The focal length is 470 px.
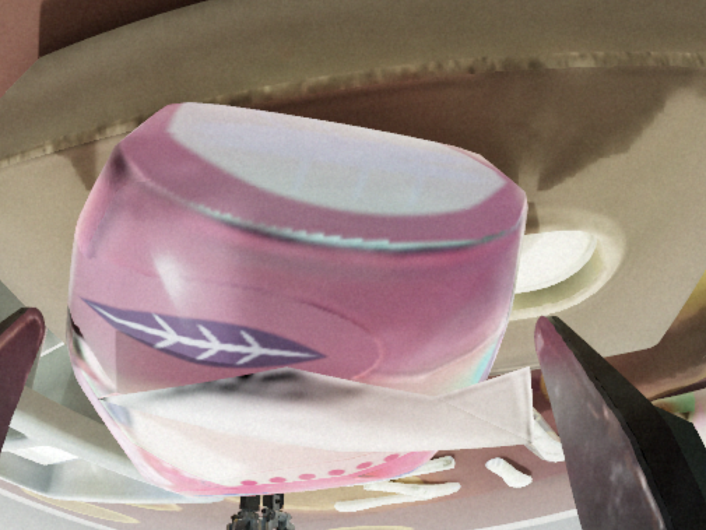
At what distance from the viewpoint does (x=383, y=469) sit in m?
0.130

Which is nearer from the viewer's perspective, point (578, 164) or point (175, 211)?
point (175, 211)

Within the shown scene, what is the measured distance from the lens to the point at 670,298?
0.138 meters

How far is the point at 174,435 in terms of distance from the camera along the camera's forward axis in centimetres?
9.2

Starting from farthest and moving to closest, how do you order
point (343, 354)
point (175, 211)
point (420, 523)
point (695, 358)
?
point (420, 523)
point (695, 358)
point (343, 354)
point (175, 211)

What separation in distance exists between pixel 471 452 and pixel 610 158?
493 mm

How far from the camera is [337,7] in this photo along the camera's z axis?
0.346ft

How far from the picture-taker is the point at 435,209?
0.213 ft

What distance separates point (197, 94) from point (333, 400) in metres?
0.064

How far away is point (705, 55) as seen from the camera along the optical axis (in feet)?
0.237

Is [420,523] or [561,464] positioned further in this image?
[420,523]

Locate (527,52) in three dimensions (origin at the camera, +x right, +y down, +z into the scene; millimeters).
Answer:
(33, -39, 78)

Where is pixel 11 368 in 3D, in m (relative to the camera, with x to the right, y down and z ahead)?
(-0.065, 0.021, 0.072)

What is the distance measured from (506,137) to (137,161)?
0.070 meters

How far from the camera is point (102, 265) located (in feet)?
0.199

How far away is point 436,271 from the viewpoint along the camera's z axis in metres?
0.070

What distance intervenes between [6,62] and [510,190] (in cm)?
19.2
